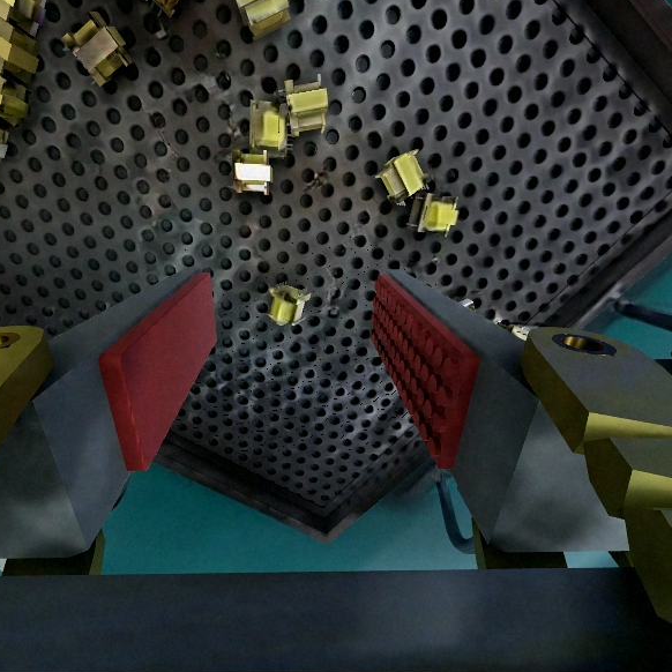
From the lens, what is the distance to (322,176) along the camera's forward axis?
0.145m

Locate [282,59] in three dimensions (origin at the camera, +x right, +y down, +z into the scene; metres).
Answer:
(-0.022, -0.104, 0.128)

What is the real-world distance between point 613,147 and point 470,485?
0.171 metres

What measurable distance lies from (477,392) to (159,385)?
0.053 meters

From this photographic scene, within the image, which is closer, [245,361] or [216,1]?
[216,1]

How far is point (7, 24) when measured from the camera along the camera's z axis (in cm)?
10.3

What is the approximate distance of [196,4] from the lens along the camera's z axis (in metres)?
0.119

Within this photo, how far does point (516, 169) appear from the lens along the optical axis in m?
0.156

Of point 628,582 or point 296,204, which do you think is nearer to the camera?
point 628,582

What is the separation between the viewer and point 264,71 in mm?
129

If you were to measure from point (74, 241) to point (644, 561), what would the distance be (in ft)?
0.621

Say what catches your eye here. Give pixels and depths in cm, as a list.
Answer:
- loose yellow component (291, 298): 14.5 cm

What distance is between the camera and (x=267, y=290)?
0.161 m

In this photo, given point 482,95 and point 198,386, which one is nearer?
point 482,95

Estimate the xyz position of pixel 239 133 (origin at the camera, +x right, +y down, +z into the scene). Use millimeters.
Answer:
(-41, -81, 135)

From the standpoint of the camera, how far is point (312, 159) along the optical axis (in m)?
0.142

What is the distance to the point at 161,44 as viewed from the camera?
4.76 inches
